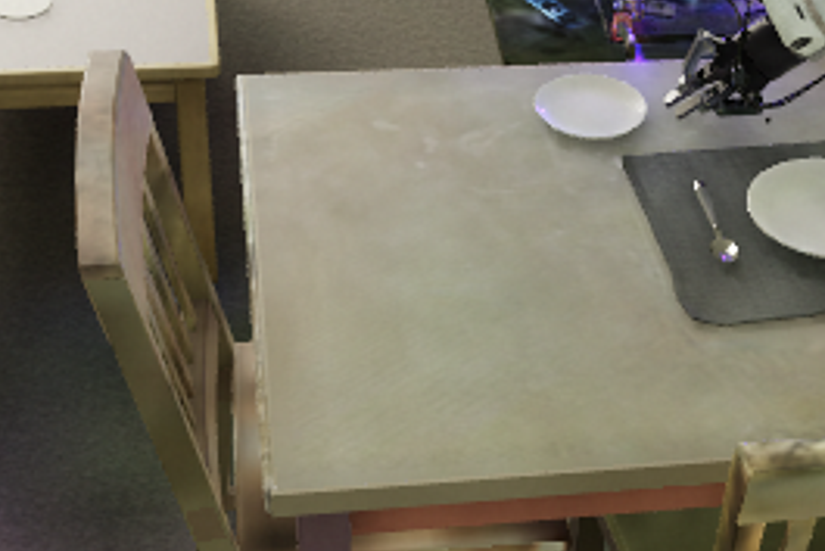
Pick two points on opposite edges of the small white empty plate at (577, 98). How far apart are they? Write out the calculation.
True size ≈ 13.9 cm
Edge pixels: (536, 107), (647, 107)
Size in pixels = 647 - 536 = 111 px
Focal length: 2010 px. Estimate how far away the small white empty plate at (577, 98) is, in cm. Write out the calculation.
Depth = focal length * true size / size in pixels = 2010 * 13.9 / 111 = 251.7 cm
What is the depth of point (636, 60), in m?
2.663
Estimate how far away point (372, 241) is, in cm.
227.1
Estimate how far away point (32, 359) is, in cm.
319.5
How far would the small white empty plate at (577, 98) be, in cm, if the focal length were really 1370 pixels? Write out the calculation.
Depth = focal length * true size / size in pixels = 1370 * 13.9 / 111 = 171.6 cm
